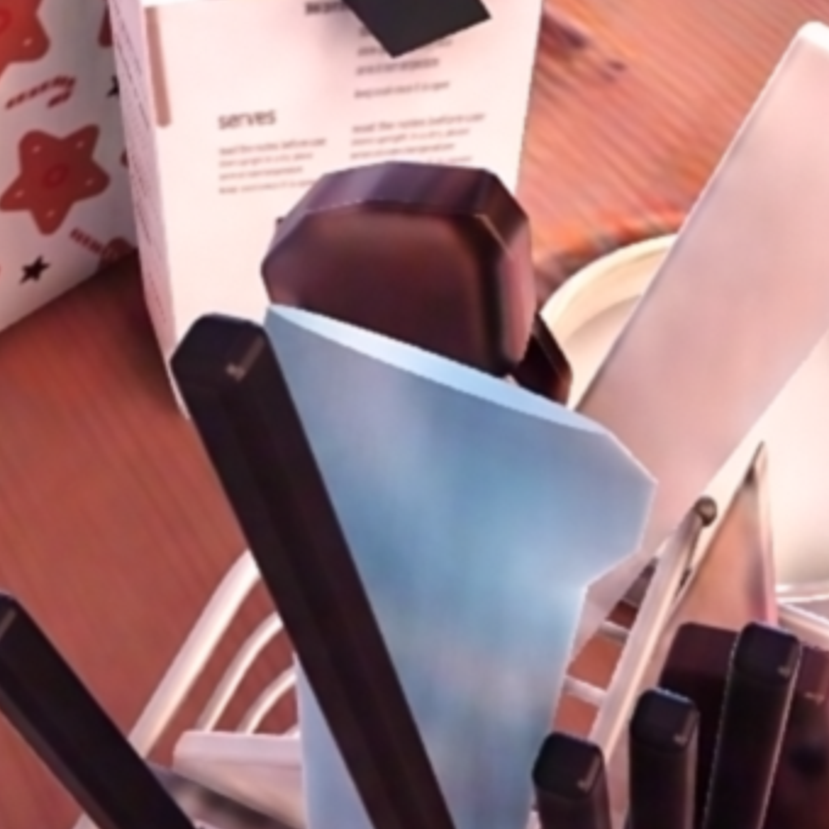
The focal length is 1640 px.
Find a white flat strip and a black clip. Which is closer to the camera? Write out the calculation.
White flat strip: at (705, 332), depth ≈ 19.8 cm
Black clip: at (396, 1), depth ≈ 27.8 cm
Depths: 19.8 < 27.8
Answer: white flat strip
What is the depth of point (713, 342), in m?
0.199
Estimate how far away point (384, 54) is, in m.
0.300
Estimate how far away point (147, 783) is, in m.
0.104
